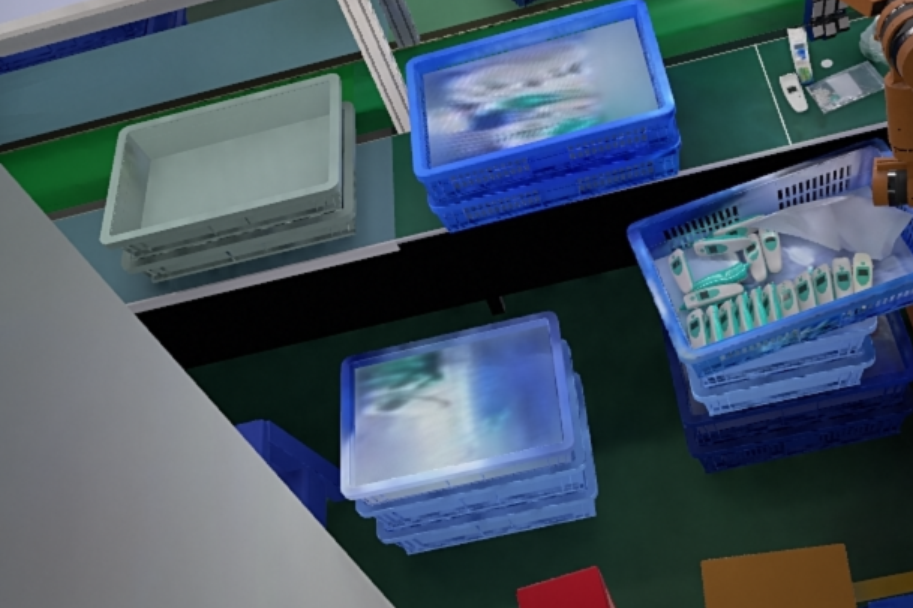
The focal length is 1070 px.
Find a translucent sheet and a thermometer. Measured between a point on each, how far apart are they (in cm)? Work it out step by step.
Translucent sheet: pixel (874, 235), depth ≈ 236.6 cm
Thermometer: pixel (703, 295), depth ≈ 237.4 cm
Gap in the image plane ≈ 39.9 cm
Depth gap = 237.4 - 236.6 = 0.8 cm
Total distance = √(gap in the image plane² + depth gap²) = √(39.9² + 0.8²) = 39.9 cm
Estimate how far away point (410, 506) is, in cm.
260.5
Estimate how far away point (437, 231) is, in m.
2.45
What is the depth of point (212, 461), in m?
1.42
